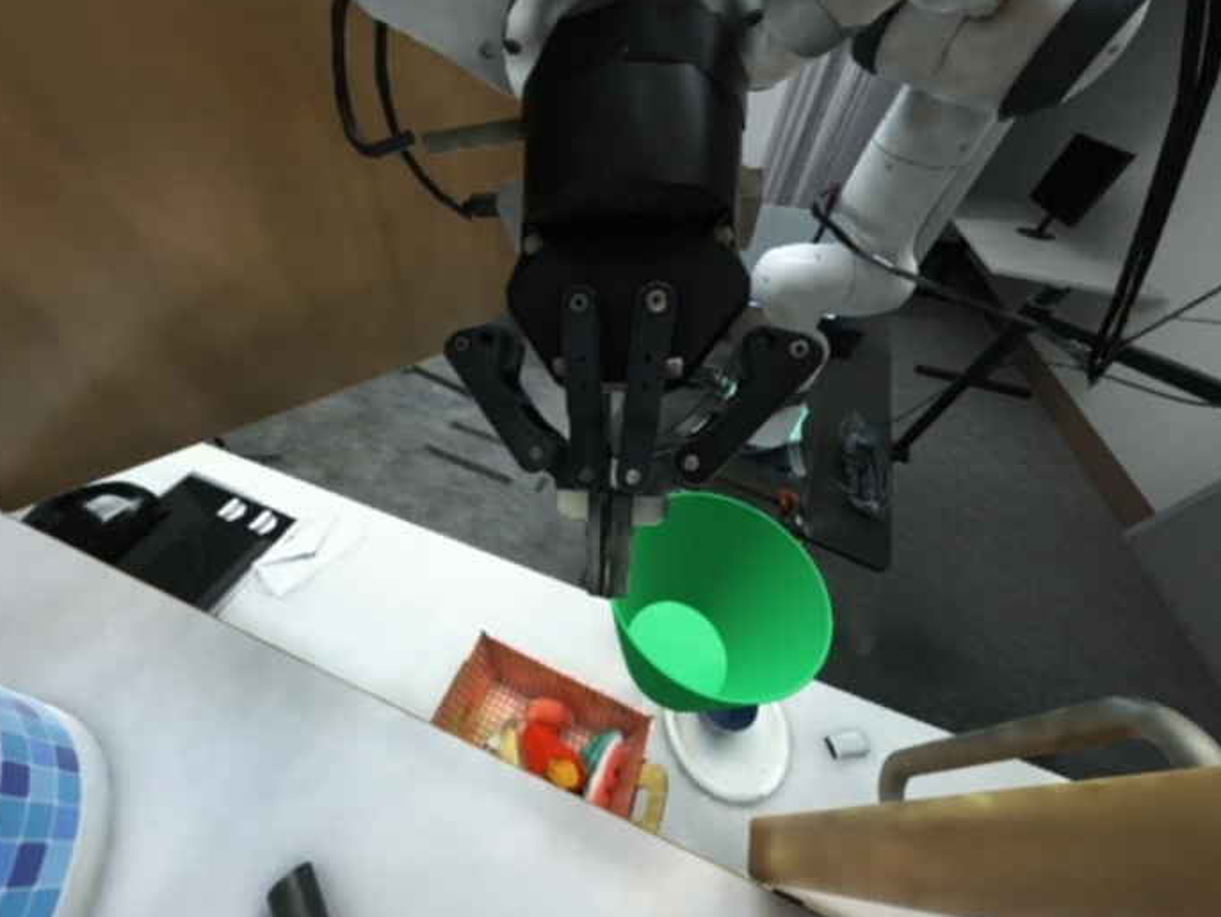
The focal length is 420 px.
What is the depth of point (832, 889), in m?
0.118
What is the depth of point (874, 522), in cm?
83.3
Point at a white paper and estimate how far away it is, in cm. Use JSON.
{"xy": [307, 554], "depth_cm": 76.7}
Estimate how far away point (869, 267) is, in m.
0.629
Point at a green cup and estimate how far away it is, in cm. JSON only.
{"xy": [730, 592], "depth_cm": 20.1}
